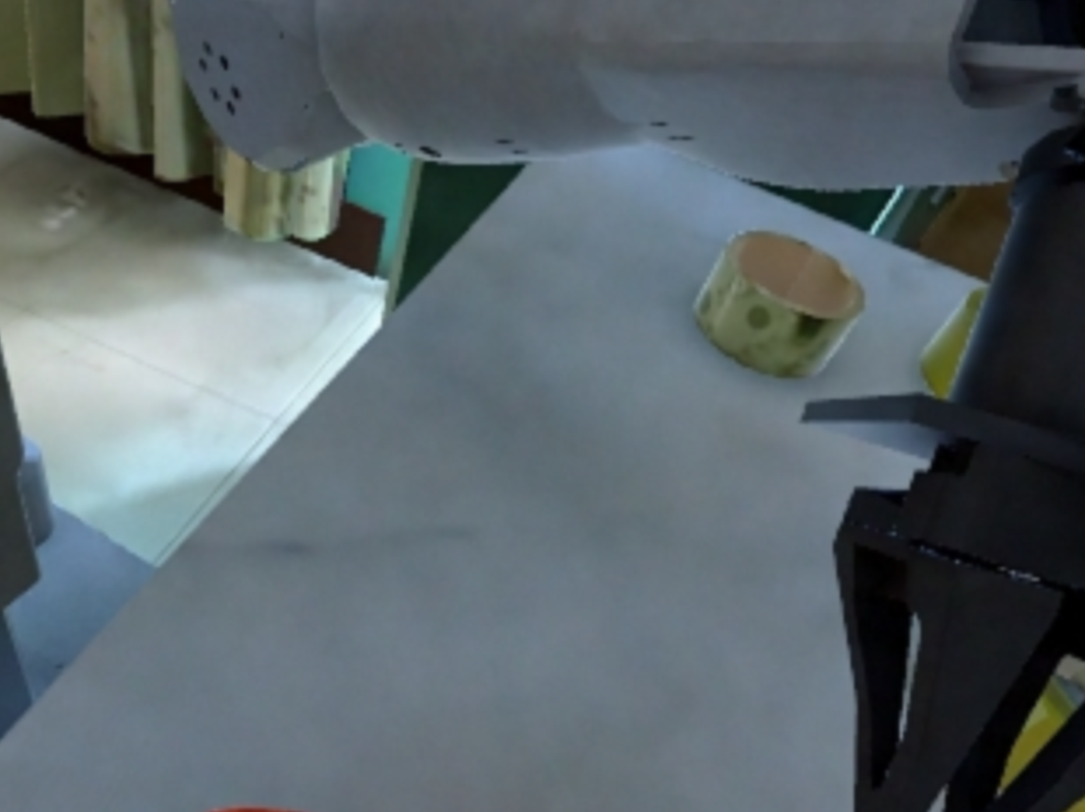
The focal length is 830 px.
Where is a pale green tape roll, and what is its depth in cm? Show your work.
Position in the image: (806, 292)
Edges: (714, 271), (842, 341)
Size in pixels = √((842 - 714)² + (341 - 271)²) = 146 px
Actual size ≈ 8.6 cm
Depth = focal length × actual size / size in pixels = 830 × 8.6 / 146 = 48.9 cm
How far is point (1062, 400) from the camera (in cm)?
16.9
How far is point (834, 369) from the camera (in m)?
0.527
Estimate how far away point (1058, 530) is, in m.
0.163
